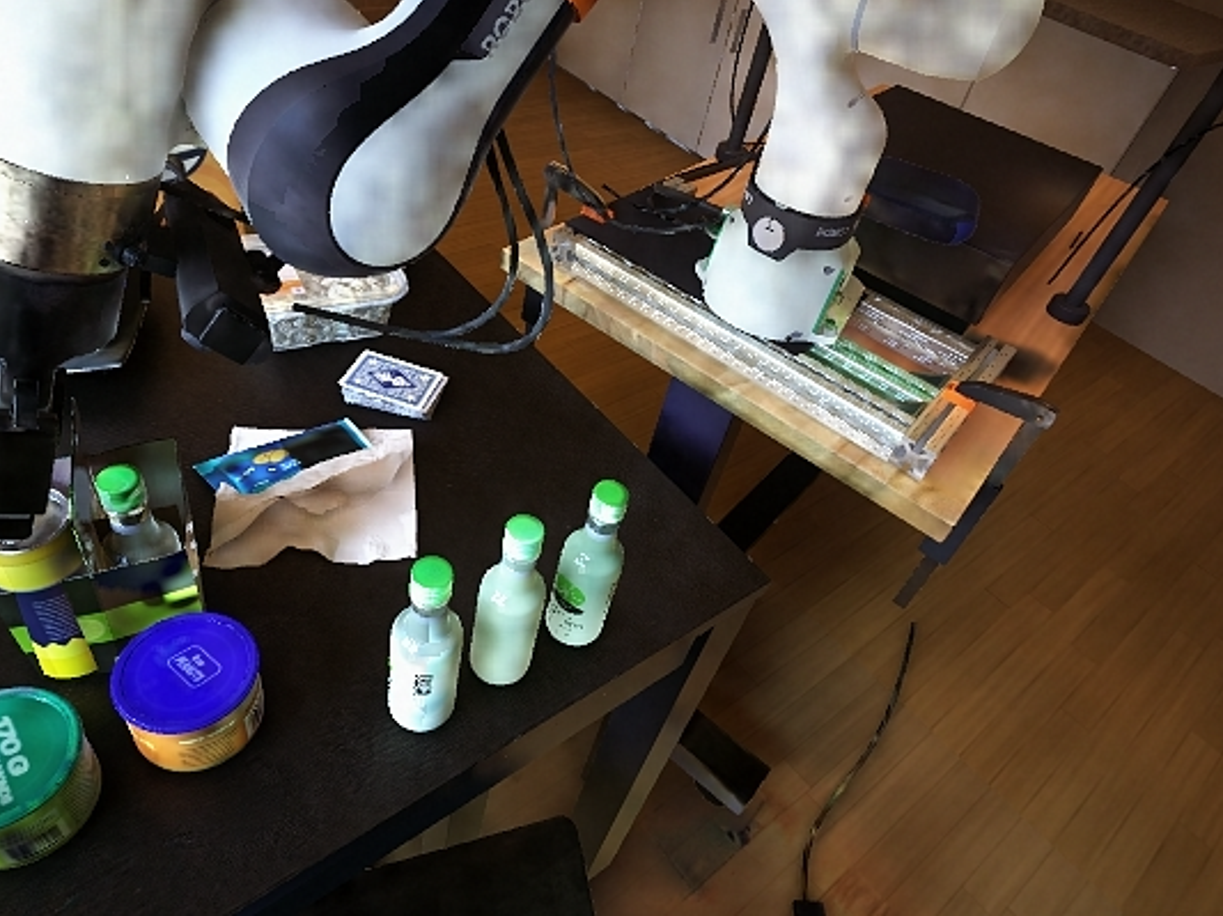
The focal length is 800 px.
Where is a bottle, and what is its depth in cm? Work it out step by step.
Location: (570, 604)
Edge pixels: (557, 571), (616, 586)
Size in pixels = √((616 − 557)² + (586 − 571)²) = 61 px
Physical size ≈ 4.6 cm
Distance = focal length × physical size / size in pixels = 800 × 4.6 / 61 = 60.3 cm
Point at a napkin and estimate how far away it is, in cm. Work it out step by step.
Location: (365, 501)
Edge pixels: (215, 502), (414, 495)
Size in pixels = √((414 − 215)² + (502 − 495)²) = 199 px
Physical size ≈ 16.9 cm
Distance = focal length × physical size / size in pixels = 800 × 16.9 / 199 = 67.9 cm
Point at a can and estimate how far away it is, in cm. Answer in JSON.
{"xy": [246, 722], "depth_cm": 54.2}
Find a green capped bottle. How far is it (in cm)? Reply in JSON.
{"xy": [145, 536], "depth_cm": 52.6}
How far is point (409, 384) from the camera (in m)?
0.83
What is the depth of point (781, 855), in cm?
131.0
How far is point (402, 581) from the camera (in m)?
0.68
